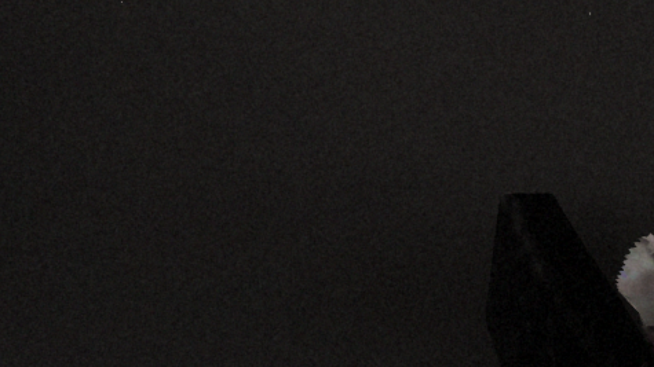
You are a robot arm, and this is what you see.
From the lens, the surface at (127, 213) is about 409mm away.
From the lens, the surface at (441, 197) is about 419mm away.
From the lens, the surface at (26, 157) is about 392mm away.
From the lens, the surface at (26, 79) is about 375mm away.
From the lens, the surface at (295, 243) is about 424mm away.
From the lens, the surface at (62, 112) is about 384mm away.
